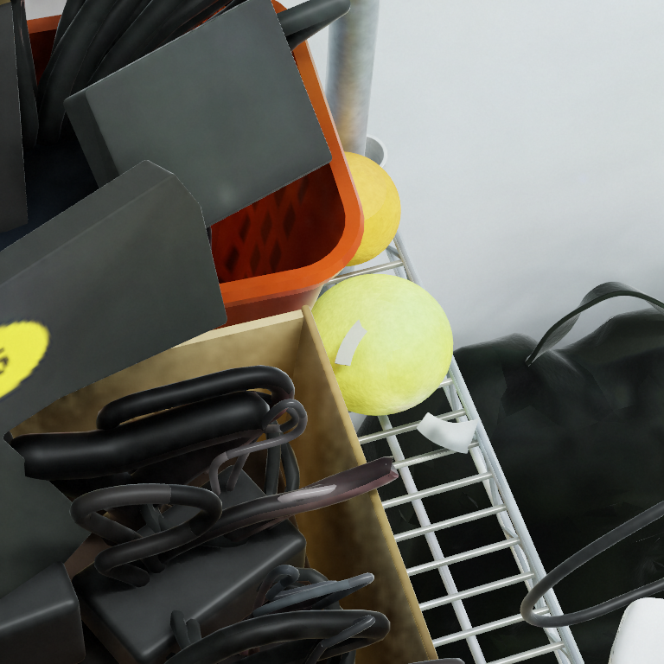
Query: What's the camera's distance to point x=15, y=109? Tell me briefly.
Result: Around 867 millimetres.
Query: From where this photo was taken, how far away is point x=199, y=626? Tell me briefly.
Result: About 819 millimetres from the camera.
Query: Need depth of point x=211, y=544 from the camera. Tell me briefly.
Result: Roughly 835 millimetres.
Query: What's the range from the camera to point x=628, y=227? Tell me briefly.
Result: About 1499 millimetres from the camera.
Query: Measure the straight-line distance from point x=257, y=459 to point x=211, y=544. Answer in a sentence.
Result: It's about 75 millimetres.
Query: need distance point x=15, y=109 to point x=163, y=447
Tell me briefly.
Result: Somewhere around 173 millimetres.
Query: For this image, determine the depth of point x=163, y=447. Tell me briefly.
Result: About 795 millimetres from the camera.
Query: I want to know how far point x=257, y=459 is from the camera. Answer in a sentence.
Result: It's about 901 millimetres away.
